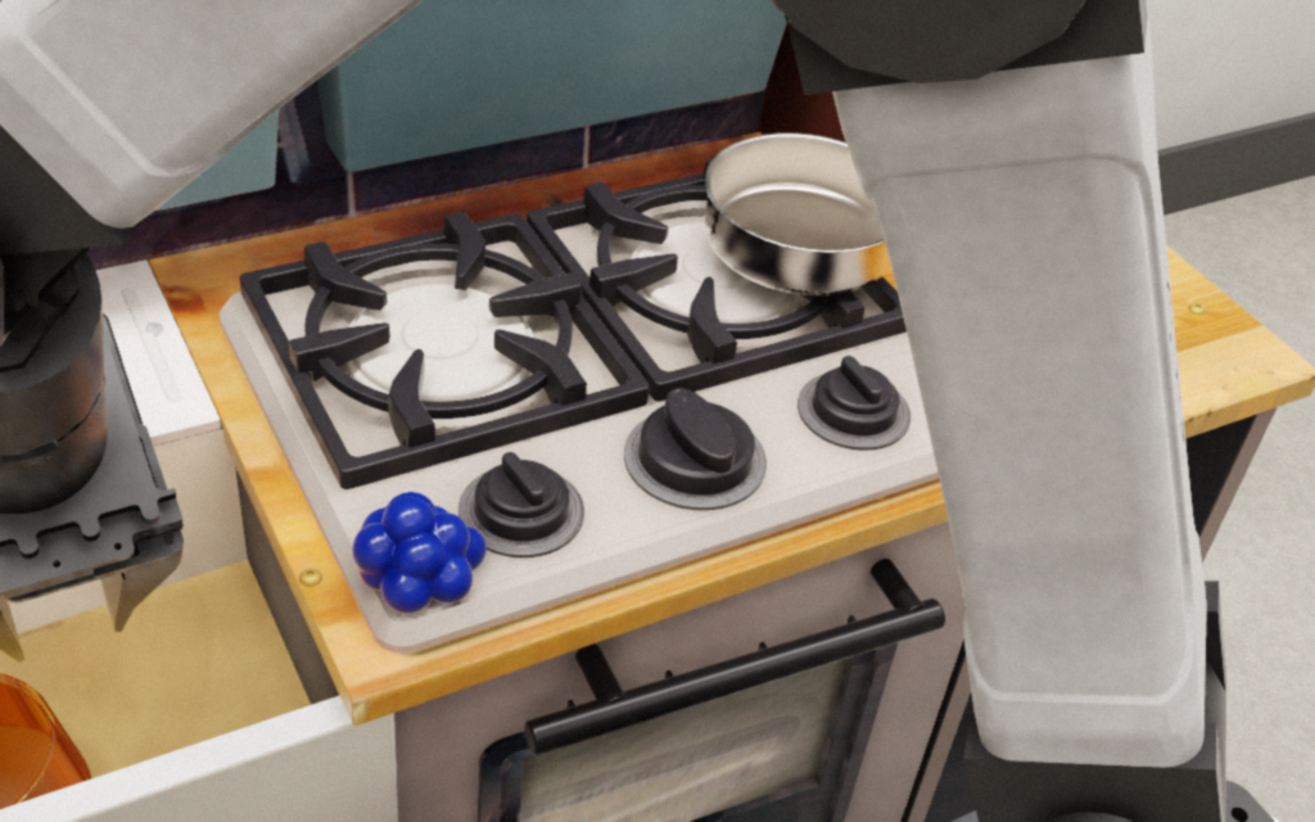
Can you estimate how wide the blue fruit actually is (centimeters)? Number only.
4.9
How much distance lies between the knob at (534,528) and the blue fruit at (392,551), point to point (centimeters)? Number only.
6.1
